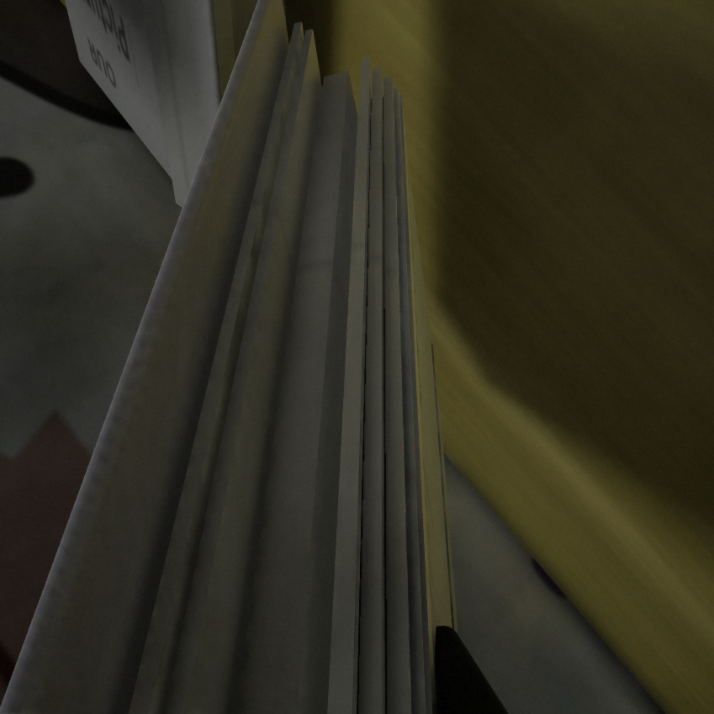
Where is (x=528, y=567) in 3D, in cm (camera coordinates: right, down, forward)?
(7.3, 9.0, 31.6)

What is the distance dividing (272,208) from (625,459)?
172mm

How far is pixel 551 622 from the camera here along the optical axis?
0.307 metres

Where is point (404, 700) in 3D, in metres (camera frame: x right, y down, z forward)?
(0.004, 0.032, 0.070)

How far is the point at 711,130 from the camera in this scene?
159 mm

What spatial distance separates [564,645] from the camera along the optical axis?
0.304m

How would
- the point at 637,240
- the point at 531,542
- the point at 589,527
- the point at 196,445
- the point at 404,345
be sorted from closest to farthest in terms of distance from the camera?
the point at 196,445 < the point at 404,345 < the point at 637,240 < the point at 589,527 < the point at 531,542

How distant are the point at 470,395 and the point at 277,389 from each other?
0.193m

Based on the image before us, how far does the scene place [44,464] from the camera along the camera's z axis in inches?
10.22

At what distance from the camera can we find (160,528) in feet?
0.238

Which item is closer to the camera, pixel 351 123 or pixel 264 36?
pixel 264 36

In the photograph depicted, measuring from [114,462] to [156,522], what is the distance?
12 mm

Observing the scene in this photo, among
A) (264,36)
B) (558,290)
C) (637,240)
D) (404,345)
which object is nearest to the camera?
(404,345)

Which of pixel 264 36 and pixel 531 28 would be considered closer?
pixel 264 36

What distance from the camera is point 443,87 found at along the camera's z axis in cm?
20.9

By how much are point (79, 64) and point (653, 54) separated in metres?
0.288

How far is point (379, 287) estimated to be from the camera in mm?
111

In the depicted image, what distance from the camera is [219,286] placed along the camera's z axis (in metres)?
0.098

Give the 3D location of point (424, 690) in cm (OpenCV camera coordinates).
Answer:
(0.7, 3.3, 7.5)

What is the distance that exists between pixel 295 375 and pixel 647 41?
0.385 feet

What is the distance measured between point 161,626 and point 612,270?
17.0 centimetres

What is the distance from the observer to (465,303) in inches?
10.10
